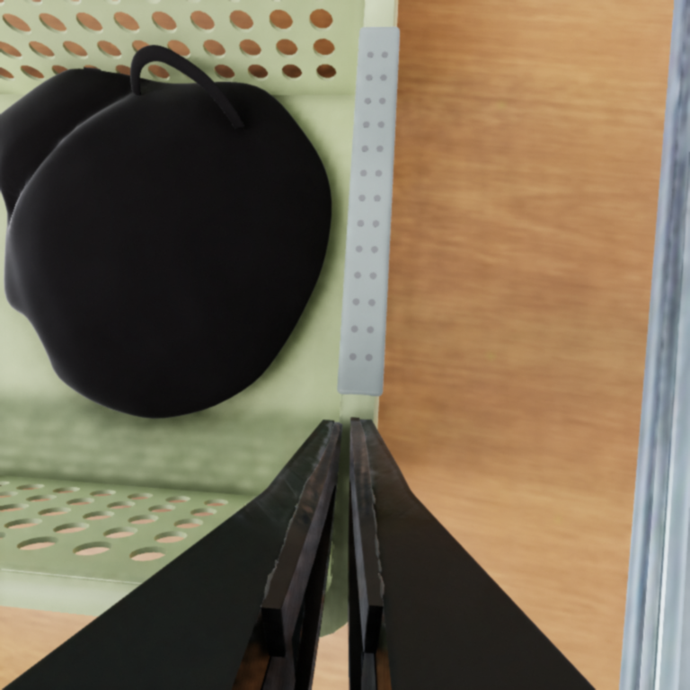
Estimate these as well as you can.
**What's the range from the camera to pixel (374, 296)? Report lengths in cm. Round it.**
around 9 cm

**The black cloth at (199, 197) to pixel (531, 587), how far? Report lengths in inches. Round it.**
around 8 in

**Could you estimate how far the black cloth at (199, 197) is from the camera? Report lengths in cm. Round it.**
around 15 cm

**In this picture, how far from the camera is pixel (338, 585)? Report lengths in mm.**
around 85 mm

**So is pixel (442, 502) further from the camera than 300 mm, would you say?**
nope

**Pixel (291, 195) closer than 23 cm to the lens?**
yep

